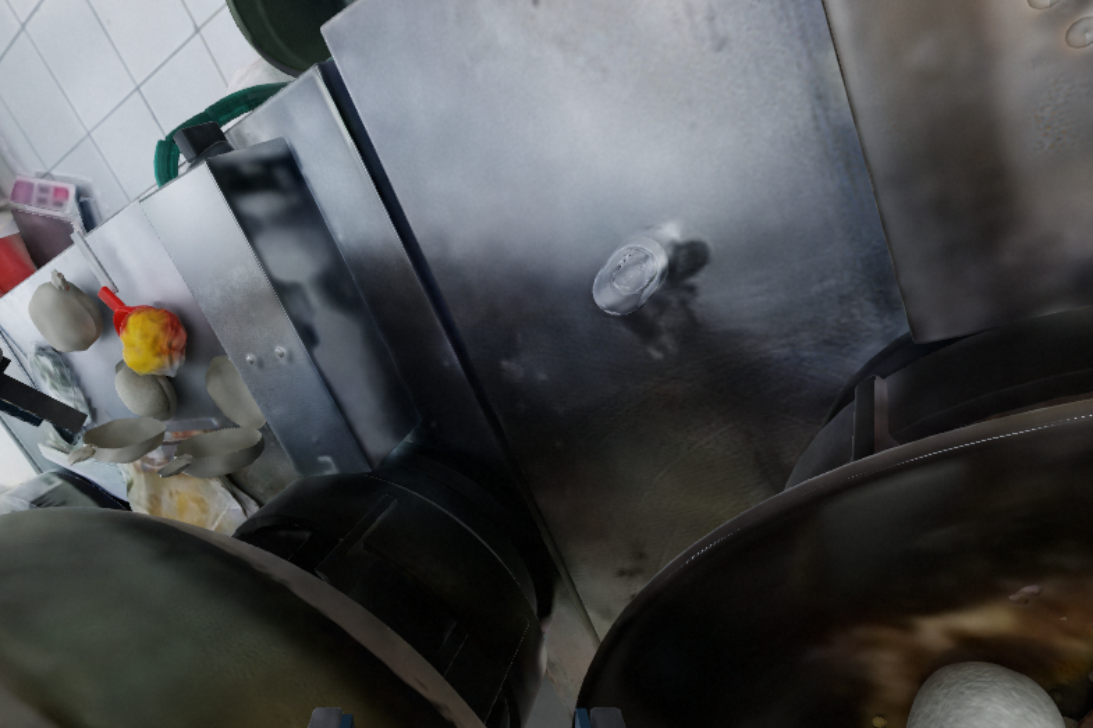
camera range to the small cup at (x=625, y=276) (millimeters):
368
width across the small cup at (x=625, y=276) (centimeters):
3.1
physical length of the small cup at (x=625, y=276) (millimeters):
50
